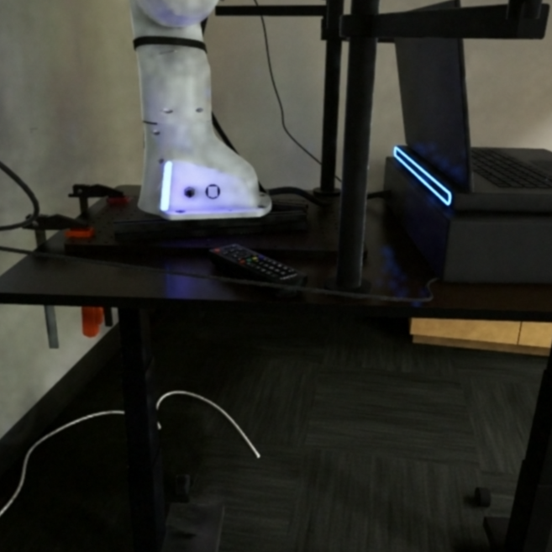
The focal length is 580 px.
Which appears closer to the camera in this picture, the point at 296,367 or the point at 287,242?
the point at 287,242

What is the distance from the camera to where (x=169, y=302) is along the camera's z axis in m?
0.722

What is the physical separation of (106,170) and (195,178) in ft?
4.020

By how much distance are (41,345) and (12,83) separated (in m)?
0.737

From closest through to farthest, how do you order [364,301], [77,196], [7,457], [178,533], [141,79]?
[364,301], [141,79], [77,196], [178,533], [7,457]

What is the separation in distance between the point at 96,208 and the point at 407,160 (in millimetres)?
584

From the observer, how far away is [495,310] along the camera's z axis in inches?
27.90

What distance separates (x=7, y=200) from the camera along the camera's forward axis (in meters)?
1.500

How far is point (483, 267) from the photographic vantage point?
2.536ft

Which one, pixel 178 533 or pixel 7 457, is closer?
pixel 178 533

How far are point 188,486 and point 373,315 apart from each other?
1.015 meters

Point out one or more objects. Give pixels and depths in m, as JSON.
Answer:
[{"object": "laptop", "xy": [439, 118], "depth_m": 0.848}]

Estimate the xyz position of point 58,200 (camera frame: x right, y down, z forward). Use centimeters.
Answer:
(-65.1, -22.6, 173.6)

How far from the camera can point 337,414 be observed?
186.2 centimetres

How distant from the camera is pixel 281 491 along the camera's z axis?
1.536 metres

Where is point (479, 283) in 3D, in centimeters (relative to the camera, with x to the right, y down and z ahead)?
(27.6, 1.0, 78.5)

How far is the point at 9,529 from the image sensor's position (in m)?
1.407

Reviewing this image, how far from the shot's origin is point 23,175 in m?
1.557
